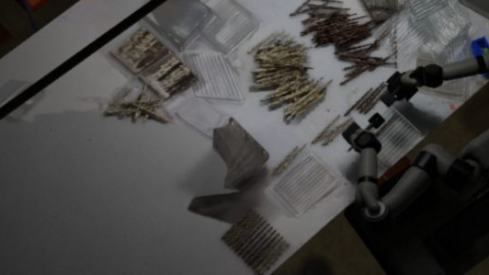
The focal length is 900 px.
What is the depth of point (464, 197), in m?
3.027
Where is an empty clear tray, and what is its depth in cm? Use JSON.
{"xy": [207, 85], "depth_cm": 330.4}
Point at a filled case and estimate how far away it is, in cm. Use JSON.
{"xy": [146, 51], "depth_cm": 333.4}
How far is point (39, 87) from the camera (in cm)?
215.3
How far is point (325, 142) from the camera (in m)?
3.240
